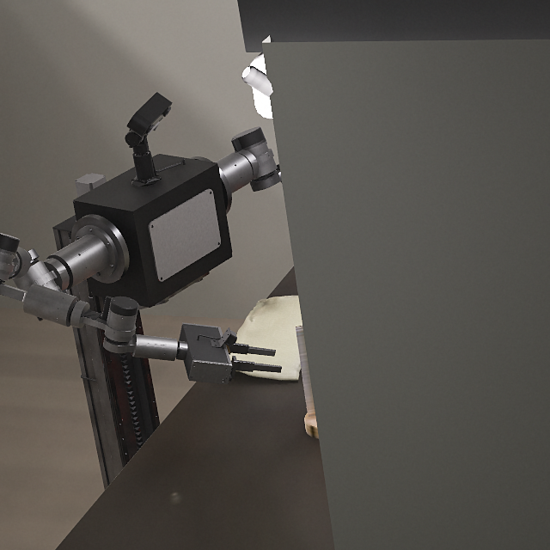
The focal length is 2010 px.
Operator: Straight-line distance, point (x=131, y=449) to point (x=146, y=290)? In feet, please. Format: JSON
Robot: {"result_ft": 2.0}
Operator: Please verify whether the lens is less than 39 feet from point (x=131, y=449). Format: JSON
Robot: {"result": true}
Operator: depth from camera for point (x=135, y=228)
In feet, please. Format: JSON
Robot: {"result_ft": 14.1}
